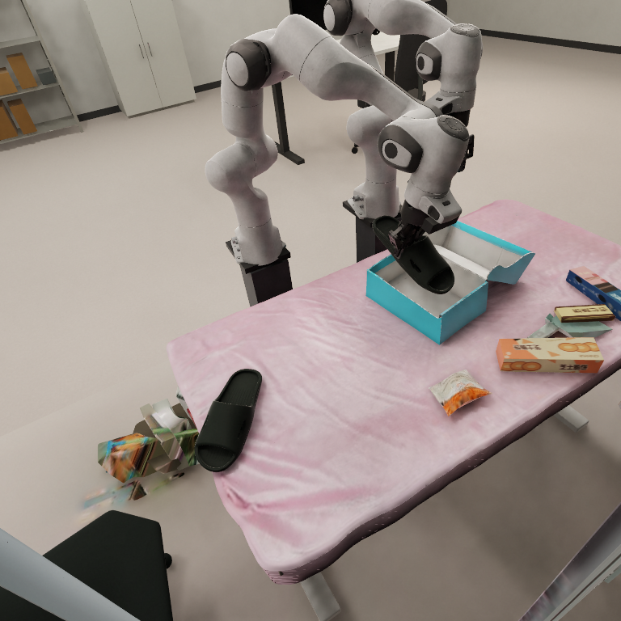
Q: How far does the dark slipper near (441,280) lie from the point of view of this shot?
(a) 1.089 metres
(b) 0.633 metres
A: (a)
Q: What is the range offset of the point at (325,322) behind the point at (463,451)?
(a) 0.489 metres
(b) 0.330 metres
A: (b)
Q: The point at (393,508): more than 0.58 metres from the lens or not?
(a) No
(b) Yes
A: (b)
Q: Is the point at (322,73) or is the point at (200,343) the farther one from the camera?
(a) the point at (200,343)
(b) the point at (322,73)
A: (a)
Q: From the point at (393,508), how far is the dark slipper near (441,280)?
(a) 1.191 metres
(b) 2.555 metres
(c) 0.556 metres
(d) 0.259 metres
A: (c)
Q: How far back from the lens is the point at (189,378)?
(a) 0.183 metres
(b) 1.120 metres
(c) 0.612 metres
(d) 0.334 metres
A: (b)
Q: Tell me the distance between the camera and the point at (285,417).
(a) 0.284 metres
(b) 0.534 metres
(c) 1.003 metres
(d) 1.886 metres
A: (c)
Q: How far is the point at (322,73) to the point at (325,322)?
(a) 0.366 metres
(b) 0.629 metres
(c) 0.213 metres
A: (b)
